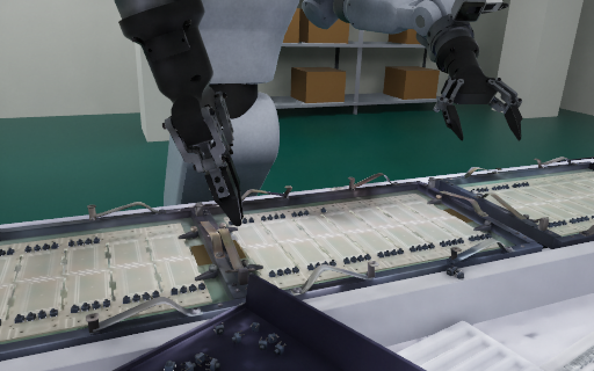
Operator: What distance is the solder pallet at pixel [559, 242] from the camera at?
[a] 22.8 in
[b] 40.2 in
[c] 70.9 in
[d] 124.9 in
Robot: a
Operator: Quick one: depth of the pale rectangular panel at pixel [181, 266]?
[a] 10.6 in
[b] 20.0 in
Robot: b
Operator: distance from the solder pallet at pixel [559, 242] to the pale rectangular panel at pixel [181, 266]?
[a] 17.8 in
[b] 11.4 in
Robot: a
Operator: checking depth order, the surface at [493, 249] or the surface at [176, 369] nearer the camera?
[a] the surface at [493, 249]
[b] the surface at [176, 369]
Robot: b
Operator: what is distance of the surface at [309, 366] to the camera
[a] 7.8 in
[b] 25.0 in
[c] 14.0 in
Robot: c
Operator: The surface at [82, 353]: less than 27 in from camera?
[a] Yes
[b] No
Robot: a
Operator: I'd like to know the distance between the surface at [207, 101] and the surface at [82, 353].
[a] 8.9 in
[b] 0.9 in
[c] 4.1 in
[d] 1.9 in
Robot: a
Operator: Is the surface at [157, 75] or the surface at [167, 213] the nearer one?
[a] the surface at [167, 213]
[b] the surface at [157, 75]
Robot: b
